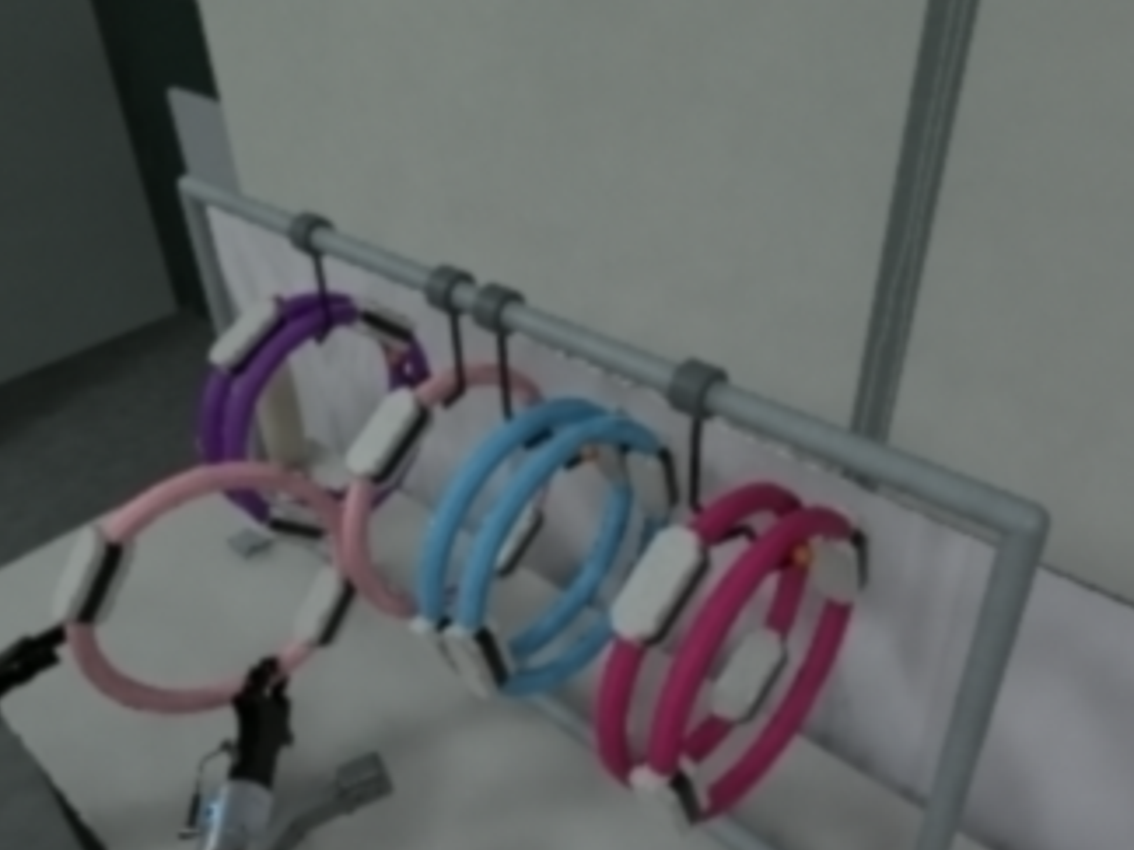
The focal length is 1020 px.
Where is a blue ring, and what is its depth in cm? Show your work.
Location: (663, 477)
Opposite edges: (488, 698), (627, 420)
Size in the image = √((627 − 488)² + (698 − 420)²) = 311 px
Actual size ≈ 27.4 cm
Distance = focal length × actual size ÷ size in the image = 1020 × 27.4 ÷ 311 = 89.9 cm
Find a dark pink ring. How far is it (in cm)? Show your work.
Location: (666, 764)
Opposite edges: (668, 832), (830, 507)
Size in the image = √((830 − 668)² + (832 − 507)²) = 363 px
Actual size ≈ 27.5 cm
Distance = focal length × actual size ÷ size in the image = 1020 × 27.5 ÷ 363 = 77.3 cm
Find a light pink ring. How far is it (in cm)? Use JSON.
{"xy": [89, 589], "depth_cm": 87.9}
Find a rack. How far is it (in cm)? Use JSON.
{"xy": [687, 386], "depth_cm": 71.3}
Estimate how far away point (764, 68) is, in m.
1.083
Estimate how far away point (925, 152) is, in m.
1.000
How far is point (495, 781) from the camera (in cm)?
106.8
